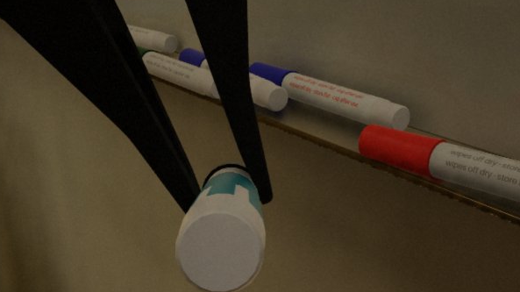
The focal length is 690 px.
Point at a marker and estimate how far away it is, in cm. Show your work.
Pixel: (359, 103)
Opposite edges: (341, 115), (349, 88)
Apparent size = sqrt((349 - 341)^2 + (115 - 88)^2) = 28 px
True size ≈ 1.5 cm
Depth = focal length * true size / apparent size = 690 * 1.5 / 28 = 37.0 cm
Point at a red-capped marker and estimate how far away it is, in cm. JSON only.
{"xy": [459, 160], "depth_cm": 29.1}
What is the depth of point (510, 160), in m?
0.281
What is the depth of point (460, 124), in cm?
35.3
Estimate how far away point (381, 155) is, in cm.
31.8
